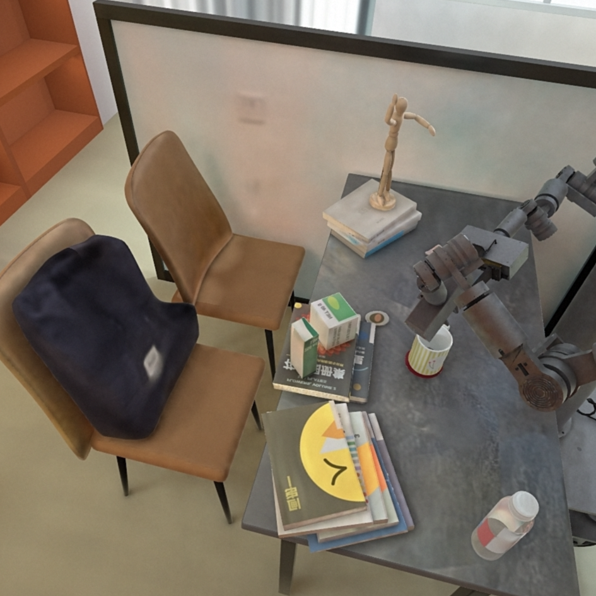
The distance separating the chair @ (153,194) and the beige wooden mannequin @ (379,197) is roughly 0.66 m.
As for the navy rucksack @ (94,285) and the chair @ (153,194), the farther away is the chair.
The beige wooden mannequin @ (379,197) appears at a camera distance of 1.42 m.
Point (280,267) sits 1.84 m from the camera.
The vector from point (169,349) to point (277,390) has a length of 0.67 m.
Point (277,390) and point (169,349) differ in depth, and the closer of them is point (169,349).
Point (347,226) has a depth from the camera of 1.37 m.
